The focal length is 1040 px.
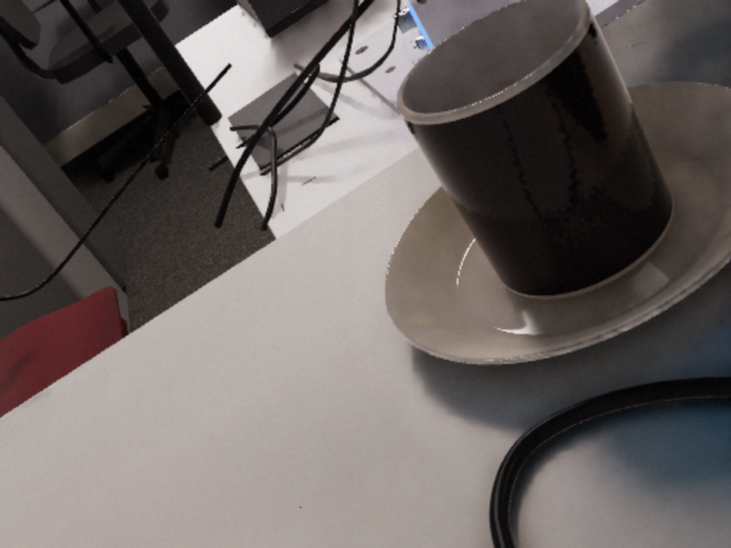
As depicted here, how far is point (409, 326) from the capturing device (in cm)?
46.6

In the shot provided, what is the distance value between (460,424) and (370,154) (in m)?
0.61

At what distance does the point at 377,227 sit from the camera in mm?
590

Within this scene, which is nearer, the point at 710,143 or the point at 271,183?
the point at 710,143

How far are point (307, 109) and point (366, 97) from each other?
0.269ft

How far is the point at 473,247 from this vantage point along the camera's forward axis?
518mm

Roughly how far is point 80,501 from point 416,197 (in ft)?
0.80

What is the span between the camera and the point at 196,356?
584 millimetres

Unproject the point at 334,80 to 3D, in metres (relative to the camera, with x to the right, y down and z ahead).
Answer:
(-0.034, -0.215, 1.154)

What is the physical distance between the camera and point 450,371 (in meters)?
0.46

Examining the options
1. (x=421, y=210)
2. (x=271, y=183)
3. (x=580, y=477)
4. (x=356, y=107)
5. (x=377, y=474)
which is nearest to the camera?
(x=580, y=477)

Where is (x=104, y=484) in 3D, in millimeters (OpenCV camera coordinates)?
(-133, 108, 531)

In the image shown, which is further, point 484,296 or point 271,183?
point 271,183

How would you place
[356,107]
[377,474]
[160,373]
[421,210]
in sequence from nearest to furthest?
[377,474], [421,210], [160,373], [356,107]

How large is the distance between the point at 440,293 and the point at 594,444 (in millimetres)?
135

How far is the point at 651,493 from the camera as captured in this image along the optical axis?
352 millimetres

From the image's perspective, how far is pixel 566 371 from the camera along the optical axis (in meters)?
0.42

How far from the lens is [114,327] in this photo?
5.067 ft

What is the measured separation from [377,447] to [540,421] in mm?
80

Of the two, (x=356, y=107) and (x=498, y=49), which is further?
(x=356, y=107)

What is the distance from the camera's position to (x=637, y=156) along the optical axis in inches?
16.78

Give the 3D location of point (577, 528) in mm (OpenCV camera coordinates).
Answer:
(73, 87, 357)

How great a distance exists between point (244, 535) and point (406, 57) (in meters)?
0.77
